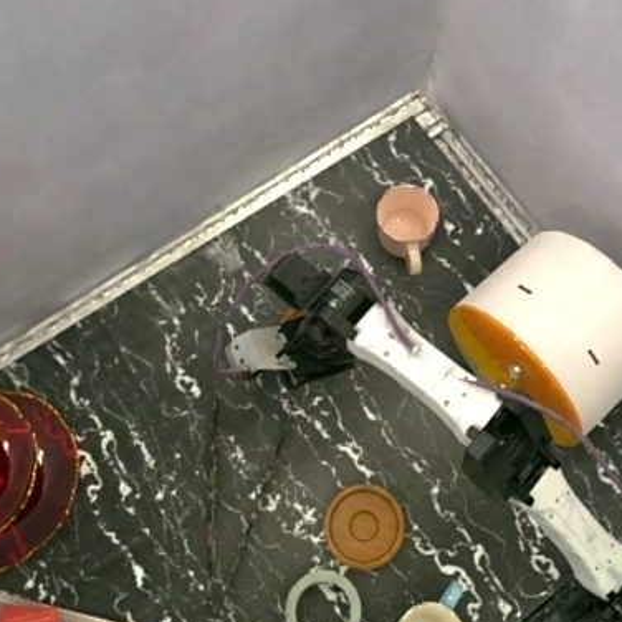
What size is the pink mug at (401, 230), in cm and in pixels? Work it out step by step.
Physical size ≈ 10.8 cm
Edges: (393, 254), (416, 187)
Apparent size = √((416 - 393)² + (254 - 187)²) = 71 px
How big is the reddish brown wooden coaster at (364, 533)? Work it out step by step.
Physical size ≈ 11.0 cm
Edges: (364, 483), (364, 568)
Apparent size = 568 - 483 = 85 px
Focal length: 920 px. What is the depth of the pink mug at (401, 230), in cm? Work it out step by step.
Distance from the camera = focal length · physical size / apparent size = 920 · 10.8 / 71 = 139.9 cm
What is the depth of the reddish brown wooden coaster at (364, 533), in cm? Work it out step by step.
Distance from the camera = focal length · physical size / apparent size = 920 · 11.0 / 85 = 119.1 cm
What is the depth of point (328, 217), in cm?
144.7
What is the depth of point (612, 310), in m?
1.150
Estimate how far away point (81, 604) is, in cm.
119.9
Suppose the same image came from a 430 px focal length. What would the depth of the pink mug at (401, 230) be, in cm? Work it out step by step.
Distance from the camera = focal length · physical size / apparent size = 430 · 10.8 / 71 = 65.4 cm
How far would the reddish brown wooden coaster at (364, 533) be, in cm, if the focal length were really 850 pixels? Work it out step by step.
Distance from the camera = focal length · physical size / apparent size = 850 · 11.0 / 85 = 110.0 cm
